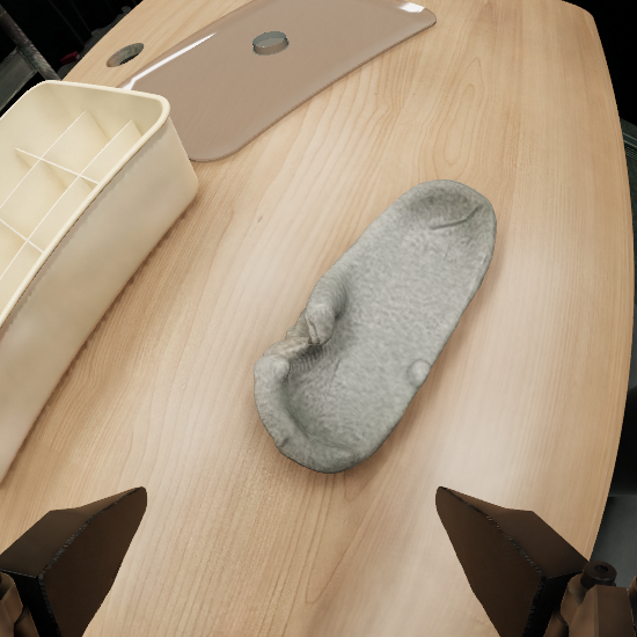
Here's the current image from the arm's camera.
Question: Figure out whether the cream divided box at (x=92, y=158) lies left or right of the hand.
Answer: left

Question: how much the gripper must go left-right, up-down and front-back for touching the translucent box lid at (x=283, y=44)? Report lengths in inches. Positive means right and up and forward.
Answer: [-0.3, 12.1, 9.0]

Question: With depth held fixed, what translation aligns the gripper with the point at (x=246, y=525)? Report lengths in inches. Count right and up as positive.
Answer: [-0.9, -2.2]

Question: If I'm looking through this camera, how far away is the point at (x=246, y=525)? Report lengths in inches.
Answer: 8.3

